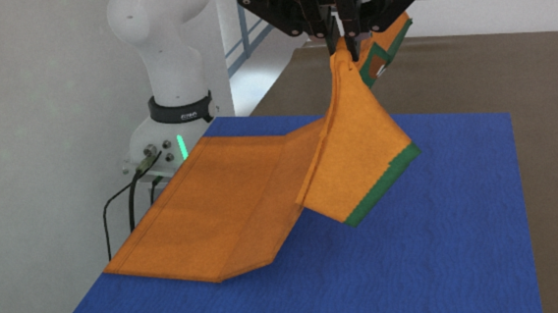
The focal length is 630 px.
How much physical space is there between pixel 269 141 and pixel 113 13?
1.284ft

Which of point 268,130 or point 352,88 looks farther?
point 268,130

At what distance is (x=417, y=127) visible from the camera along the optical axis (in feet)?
2.986

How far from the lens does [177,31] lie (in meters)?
1.139

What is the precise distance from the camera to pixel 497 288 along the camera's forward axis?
0.599 metres

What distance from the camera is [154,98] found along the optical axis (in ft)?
4.106

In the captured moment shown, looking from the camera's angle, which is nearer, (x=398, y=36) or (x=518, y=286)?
(x=518, y=286)

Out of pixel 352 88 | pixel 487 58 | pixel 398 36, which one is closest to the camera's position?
pixel 352 88

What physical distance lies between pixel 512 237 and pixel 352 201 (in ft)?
0.689

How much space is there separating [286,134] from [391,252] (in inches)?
12.19

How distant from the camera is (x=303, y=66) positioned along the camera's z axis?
1.434 metres

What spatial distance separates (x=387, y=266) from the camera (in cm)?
64.6

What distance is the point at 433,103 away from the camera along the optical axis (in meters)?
1.175

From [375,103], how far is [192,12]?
29.61 inches

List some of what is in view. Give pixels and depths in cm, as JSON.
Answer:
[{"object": "shirt", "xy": [314, 165], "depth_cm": 54.4}]

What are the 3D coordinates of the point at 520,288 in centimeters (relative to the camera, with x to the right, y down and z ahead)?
(22.4, 12.3, 59.6)

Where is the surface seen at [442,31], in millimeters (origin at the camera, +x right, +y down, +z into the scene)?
(390, -299, 1524)

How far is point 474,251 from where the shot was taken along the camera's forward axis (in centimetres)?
65.1
